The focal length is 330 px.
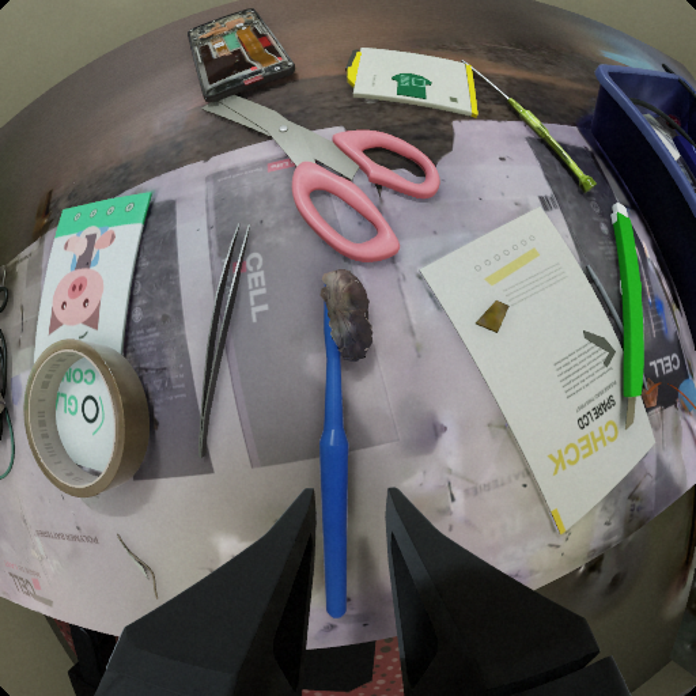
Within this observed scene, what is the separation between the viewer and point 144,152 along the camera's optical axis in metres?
0.194

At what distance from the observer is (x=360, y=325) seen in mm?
159

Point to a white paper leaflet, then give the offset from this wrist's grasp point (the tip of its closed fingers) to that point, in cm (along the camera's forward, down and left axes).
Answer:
(574, 431), offset (6.8, 0.1, -13.9)

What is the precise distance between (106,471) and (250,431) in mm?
86

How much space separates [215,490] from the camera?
0.167m

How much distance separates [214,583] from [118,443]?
135mm

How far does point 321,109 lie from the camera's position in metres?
0.197

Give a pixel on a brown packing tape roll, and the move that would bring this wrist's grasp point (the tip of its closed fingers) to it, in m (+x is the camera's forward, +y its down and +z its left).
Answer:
(133, 439), offset (0.048, -0.001, 0.116)

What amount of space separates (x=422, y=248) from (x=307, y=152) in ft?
0.311

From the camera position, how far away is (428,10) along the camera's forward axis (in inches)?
8.65

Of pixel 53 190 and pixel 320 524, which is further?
pixel 53 190

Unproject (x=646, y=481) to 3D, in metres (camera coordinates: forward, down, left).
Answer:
(0.167, 0.102, -0.227)

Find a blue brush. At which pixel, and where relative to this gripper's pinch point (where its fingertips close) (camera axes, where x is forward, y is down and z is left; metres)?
(337, 313), offset (0.057, -0.067, 0.006)

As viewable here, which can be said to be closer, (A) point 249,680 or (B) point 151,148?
(A) point 249,680

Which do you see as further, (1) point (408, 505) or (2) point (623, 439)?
(2) point (623, 439)

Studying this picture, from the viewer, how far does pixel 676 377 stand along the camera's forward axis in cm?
17.6

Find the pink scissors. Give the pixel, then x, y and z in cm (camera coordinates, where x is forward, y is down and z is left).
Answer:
(386, 242), at (17.5, -5.7, -2.1)

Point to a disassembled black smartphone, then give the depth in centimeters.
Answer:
(231,42), 19.9 centimeters

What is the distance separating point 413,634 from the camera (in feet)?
0.212

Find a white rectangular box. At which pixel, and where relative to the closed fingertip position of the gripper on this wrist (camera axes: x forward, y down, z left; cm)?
[456, 97], offset (9.3, -24.0, -8.1)

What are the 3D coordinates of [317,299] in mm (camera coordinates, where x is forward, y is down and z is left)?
(180, -26, 17)

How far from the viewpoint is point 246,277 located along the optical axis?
7.14 inches

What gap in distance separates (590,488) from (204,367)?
249 millimetres
